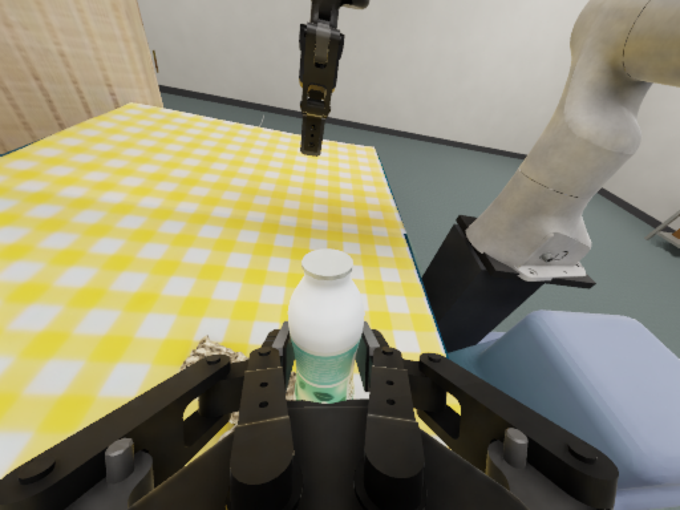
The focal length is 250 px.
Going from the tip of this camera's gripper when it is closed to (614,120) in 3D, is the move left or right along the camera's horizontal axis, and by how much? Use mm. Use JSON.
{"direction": "right", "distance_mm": 358}

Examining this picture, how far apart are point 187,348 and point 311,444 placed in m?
0.246

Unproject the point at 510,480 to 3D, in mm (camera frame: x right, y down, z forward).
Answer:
(42, 55, 61)

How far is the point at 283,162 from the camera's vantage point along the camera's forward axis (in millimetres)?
606

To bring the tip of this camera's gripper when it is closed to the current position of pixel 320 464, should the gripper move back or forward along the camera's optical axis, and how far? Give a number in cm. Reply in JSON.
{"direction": "back", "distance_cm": 8.9}

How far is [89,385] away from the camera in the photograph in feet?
0.709

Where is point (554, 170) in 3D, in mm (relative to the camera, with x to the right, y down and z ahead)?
(309, -121, 360)

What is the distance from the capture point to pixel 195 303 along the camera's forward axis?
29.1cm

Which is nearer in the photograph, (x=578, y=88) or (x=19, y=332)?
(x=19, y=332)

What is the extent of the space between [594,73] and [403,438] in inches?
19.61

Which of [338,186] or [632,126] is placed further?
[338,186]

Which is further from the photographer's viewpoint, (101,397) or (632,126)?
(632,126)

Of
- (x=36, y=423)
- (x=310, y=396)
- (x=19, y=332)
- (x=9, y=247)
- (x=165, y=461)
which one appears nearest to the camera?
(x=165, y=461)

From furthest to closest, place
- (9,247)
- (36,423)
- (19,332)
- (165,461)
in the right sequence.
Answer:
(9,247), (19,332), (36,423), (165,461)

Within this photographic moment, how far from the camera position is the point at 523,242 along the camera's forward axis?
0.415 m

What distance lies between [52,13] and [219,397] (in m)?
0.934

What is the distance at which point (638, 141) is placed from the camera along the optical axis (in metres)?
0.324

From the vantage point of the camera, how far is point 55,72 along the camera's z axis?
598mm

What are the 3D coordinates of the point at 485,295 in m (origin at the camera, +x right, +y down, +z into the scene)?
(0.288, 0.080, 0.495)

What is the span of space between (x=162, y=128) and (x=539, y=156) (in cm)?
79.4

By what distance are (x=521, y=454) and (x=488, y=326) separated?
597 millimetres

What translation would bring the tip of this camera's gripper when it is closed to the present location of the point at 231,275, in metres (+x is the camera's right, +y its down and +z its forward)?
(-0.135, -0.023, 0.185)

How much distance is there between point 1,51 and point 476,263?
1094 millimetres

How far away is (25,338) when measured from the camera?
233 millimetres

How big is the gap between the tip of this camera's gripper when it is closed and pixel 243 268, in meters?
0.234

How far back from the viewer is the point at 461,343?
2.047 feet

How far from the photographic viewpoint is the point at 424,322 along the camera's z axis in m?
0.326
